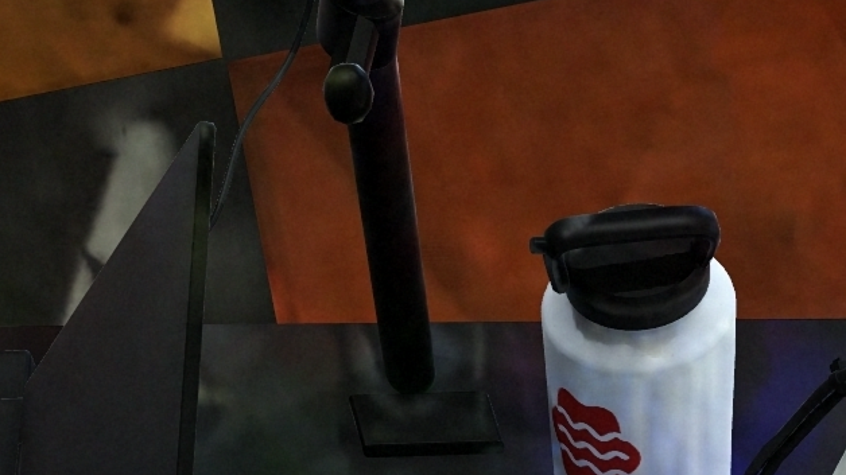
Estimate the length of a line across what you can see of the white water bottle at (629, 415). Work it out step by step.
Actual span ≈ 9.0 cm
Edge pixels: (549, 422), (732, 408)
Apparent span = √((732 - 549)² + (422 - 408)²) = 184 px
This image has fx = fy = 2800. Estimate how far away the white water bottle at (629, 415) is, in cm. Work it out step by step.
Depth = focal length × actual span / apparent span = 2800 × 9.0 / 184 = 137.0 cm
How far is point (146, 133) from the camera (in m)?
2.680
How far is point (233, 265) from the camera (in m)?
2.589
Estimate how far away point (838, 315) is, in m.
2.507
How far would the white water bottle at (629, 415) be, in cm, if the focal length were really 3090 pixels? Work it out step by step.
Depth = focal length × actual span / apparent span = 3090 × 9.0 / 184 = 151.1 cm
